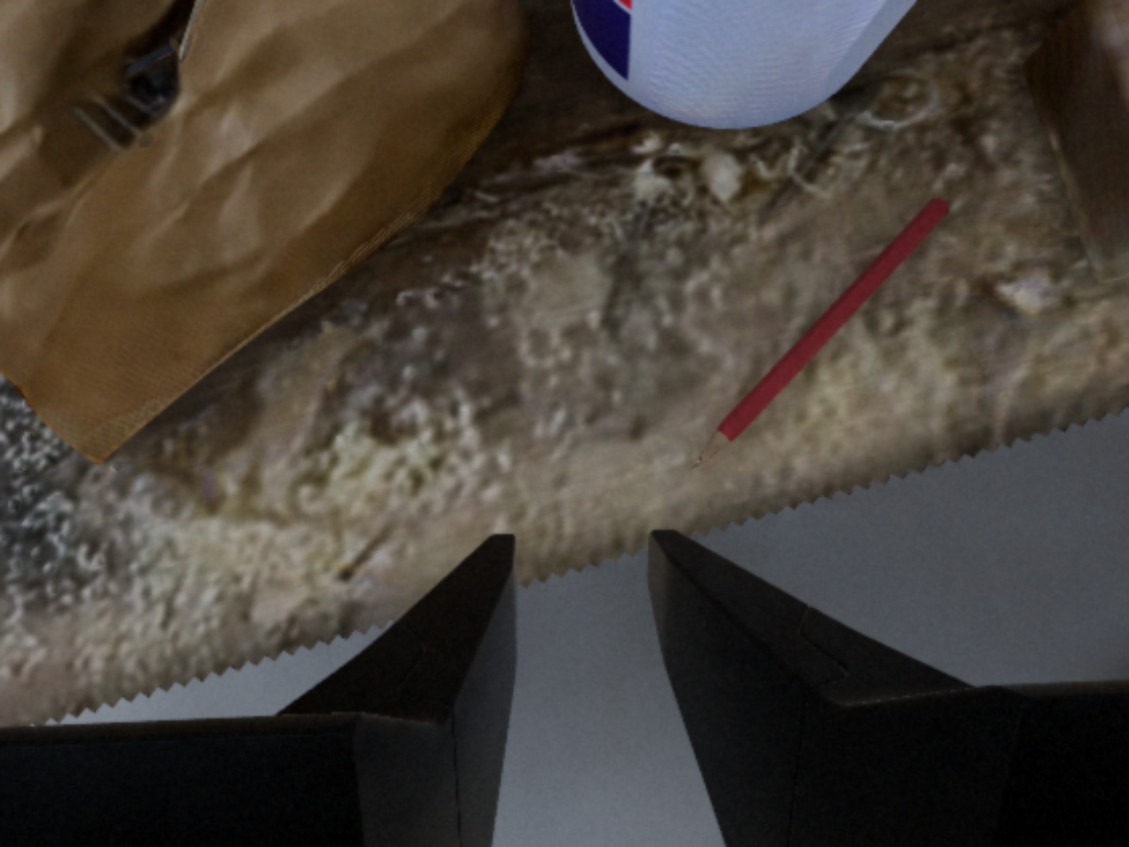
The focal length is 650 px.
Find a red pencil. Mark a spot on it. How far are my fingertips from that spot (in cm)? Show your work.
Where the fingertips would meet: at (582, 562), depth ≈ 11.1 cm
Red pencil: at (813, 338), depth ≈ 17.7 cm
Forward = object depth - fingertip depth = 17.7 - 11.1 = 6.6 cm
Right of the fingertips ≈ 6.6 cm
Down from the fingertips ≈ -4.5 cm
Distance = √(forward² + right² + down²) = √(6.6² + 6.6² + (-4.5)²) = 10.4 cm
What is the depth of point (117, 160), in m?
0.18
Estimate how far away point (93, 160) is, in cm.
17.7
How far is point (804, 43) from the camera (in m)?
0.15
